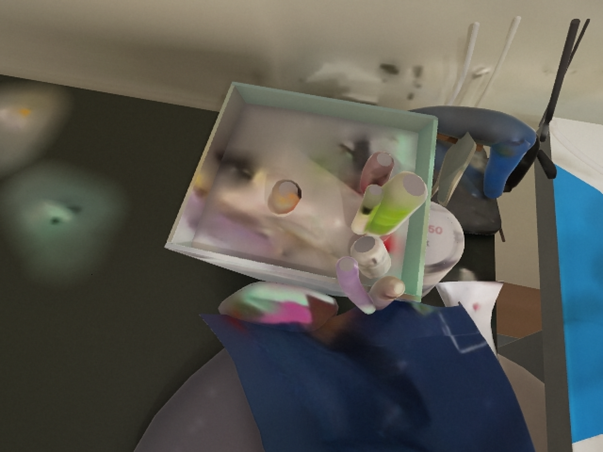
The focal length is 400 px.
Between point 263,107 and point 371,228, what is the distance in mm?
181

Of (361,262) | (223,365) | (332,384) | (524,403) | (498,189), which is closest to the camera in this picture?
(332,384)

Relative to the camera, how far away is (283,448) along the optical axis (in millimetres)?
279

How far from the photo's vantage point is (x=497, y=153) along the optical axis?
381 millimetres

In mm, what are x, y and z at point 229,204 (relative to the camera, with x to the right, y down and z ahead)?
(-64, -19, 358)

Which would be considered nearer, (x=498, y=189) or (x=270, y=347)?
(x=270, y=347)

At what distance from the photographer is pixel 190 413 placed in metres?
0.320

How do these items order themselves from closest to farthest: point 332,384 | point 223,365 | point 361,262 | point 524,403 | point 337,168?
point 332,384 < point 361,262 < point 223,365 < point 337,168 < point 524,403

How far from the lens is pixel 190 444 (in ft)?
1.008

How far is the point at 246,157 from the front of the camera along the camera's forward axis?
1.248 ft

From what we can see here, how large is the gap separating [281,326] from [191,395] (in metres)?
0.097

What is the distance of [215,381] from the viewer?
33.2cm

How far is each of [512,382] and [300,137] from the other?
40.1 centimetres

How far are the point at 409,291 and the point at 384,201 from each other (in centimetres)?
7.9

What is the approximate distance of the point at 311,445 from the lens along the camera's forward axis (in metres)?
0.279

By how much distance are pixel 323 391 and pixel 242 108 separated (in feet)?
0.924

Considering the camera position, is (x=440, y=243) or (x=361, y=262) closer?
(x=361, y=262)

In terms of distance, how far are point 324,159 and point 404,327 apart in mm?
166

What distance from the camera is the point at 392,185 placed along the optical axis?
285mm

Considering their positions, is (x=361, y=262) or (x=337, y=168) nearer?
(x=361, y=262)

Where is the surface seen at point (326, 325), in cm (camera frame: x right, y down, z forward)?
(2.0, 8.0, 32.3)

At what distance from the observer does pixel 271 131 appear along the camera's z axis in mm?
394

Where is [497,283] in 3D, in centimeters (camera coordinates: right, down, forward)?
(19.7, 5.8, 40.5)
